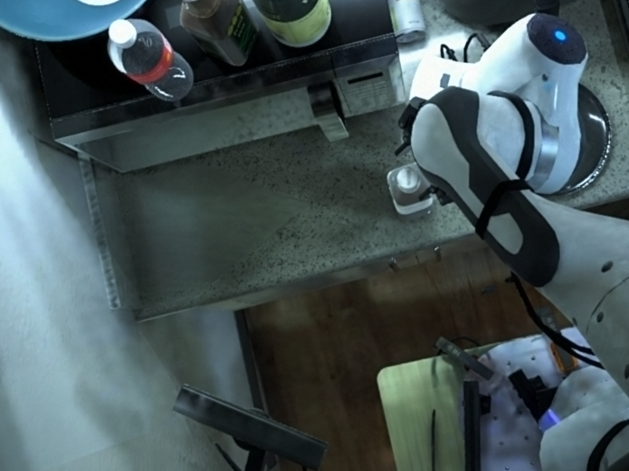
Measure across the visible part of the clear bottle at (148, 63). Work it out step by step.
Physical span ≈ 6.1 cm
Edges: (133, 79), (169, 43)
Span in the image = √((169 - 133)² + (79 - 43)²) = 51 px
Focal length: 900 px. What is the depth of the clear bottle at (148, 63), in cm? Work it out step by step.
Depth = focal length × physical span / span in the image = 900 × 6.1 / 51 = 107.6 cm
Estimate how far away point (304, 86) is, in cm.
119.7
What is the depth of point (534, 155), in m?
0.90
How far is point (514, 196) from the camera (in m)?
0.79
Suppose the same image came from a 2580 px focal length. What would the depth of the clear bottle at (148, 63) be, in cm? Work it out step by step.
Depth = focal length × physical span / span in the image = 2580 × 6.1 / 51 = 308.6 cm
